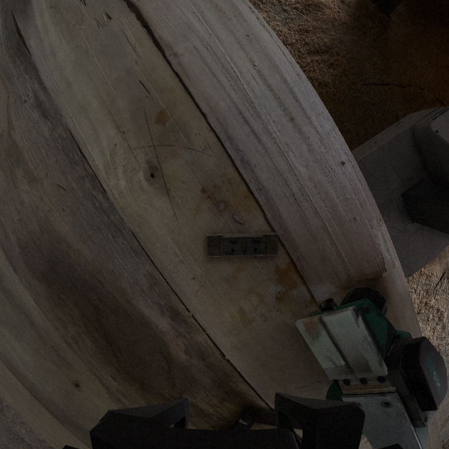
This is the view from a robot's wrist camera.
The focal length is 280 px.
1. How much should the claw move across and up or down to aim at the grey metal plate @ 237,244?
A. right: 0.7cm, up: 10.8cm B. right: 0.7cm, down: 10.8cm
A. right: 0.7cm, up: 10.8cm
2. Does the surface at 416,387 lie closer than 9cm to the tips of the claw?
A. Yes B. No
B. No
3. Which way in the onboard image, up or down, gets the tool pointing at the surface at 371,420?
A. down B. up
A. down
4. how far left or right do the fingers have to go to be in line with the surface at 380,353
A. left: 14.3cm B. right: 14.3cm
B. right: 14.3cm
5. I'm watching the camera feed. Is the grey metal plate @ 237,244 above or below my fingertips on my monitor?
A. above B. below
A. above
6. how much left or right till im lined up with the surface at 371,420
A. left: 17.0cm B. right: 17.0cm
B. right: 17.0cm
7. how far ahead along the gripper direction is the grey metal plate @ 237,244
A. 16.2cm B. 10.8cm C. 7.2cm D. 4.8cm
A. 16.2cm
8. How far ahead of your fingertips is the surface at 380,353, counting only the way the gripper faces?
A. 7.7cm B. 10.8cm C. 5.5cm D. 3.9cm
A. 7.7cm
